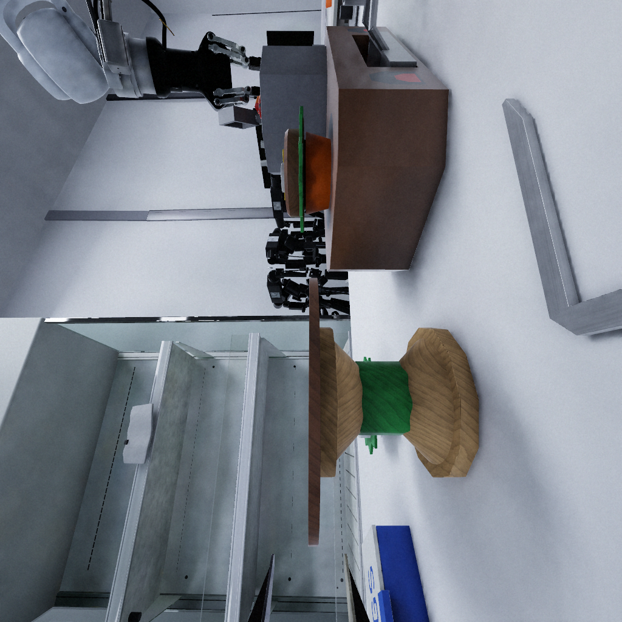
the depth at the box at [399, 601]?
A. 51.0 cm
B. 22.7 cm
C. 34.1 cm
B. 22.7 cm
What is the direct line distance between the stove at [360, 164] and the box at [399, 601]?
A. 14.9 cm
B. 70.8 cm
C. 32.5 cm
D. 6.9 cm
C. 32.5 cm
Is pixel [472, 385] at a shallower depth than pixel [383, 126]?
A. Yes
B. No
A. Yes
